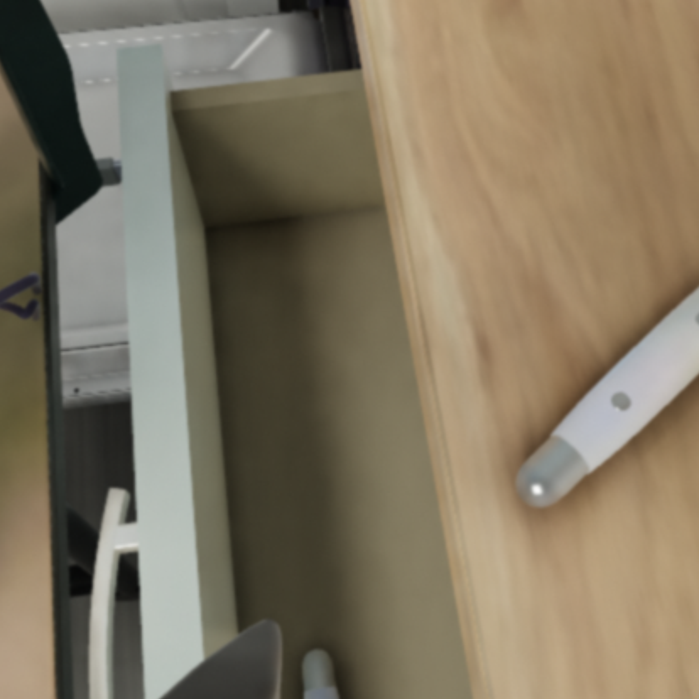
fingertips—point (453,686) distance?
Roughly 283 millimeters.
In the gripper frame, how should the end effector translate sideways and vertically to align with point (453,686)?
37 millimeters to the right; 106 millimeters down.
